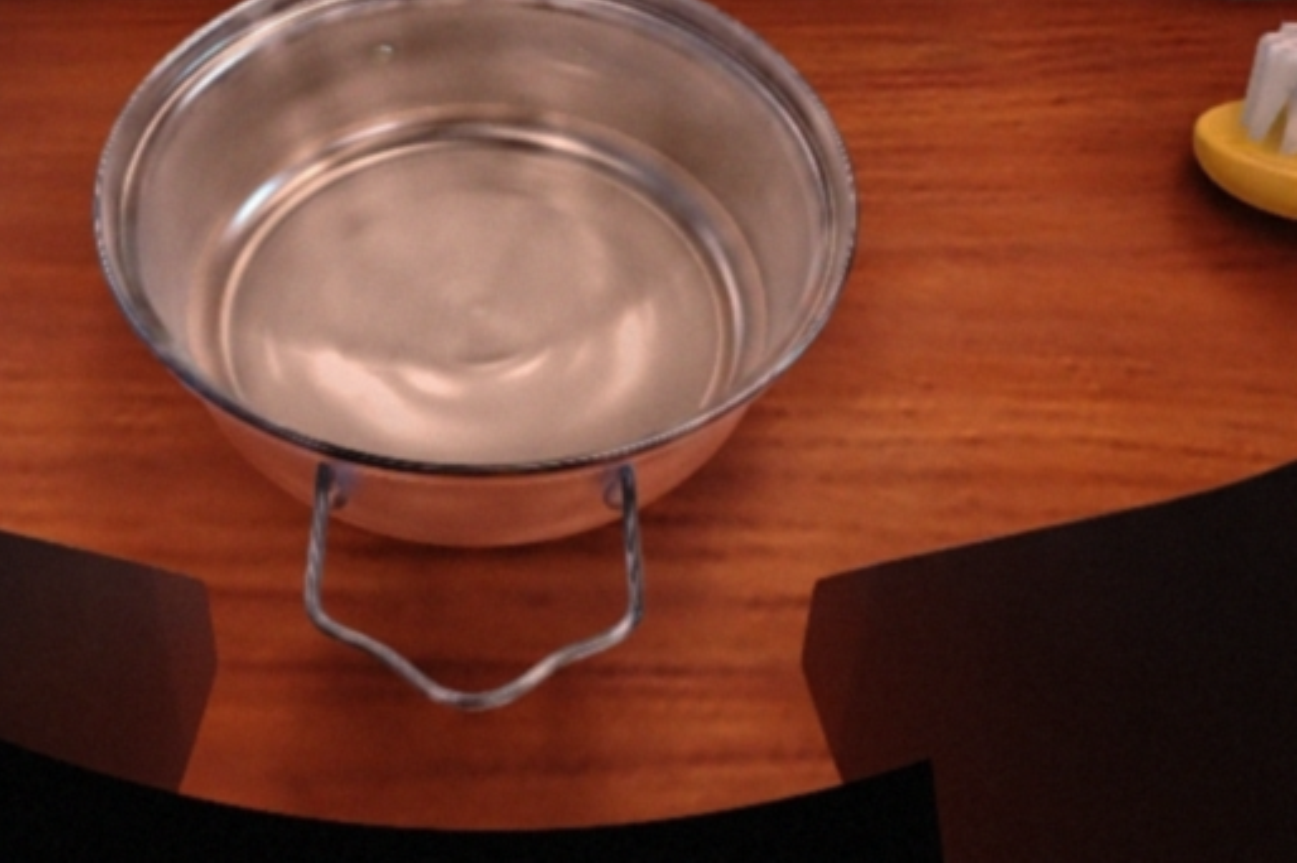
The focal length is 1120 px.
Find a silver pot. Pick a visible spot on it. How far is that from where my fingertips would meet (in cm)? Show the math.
Where the fingertips would meet: pixel (509, 618), depth ≈ 11.7 cm
Silver pot: pixel (435, 329), depth ≈ 17.0 cm
Forward = object depth - fingertip depth = 17.0 - 11.7 = 5.3 cm
Right of the fingertips ≈ -1.0 cm
Down from the fingertips ≈ -3.4 cm
Straight-line distance = sqrt(forward^2 + right^2 + down^2) = sqrt(5.3^2 + (-1.0)^2 + (-3.4)^2) = 6.4 cm
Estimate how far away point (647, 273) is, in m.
0.178
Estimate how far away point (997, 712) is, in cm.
7.6
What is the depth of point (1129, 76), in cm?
21.1
